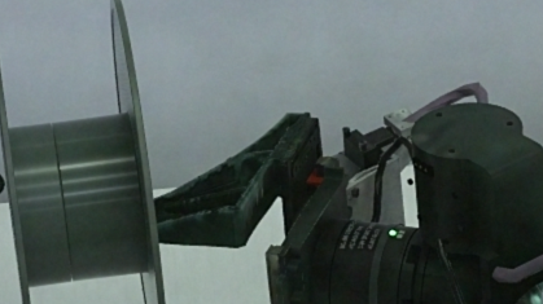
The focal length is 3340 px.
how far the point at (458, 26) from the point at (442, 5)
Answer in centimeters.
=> 2
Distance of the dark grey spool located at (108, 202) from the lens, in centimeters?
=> 164
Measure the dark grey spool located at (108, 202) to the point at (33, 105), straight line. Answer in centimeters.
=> 49
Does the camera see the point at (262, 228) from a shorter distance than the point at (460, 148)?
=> No.
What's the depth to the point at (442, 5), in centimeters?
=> 210
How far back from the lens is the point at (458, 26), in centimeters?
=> 211
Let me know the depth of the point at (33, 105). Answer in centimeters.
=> 212
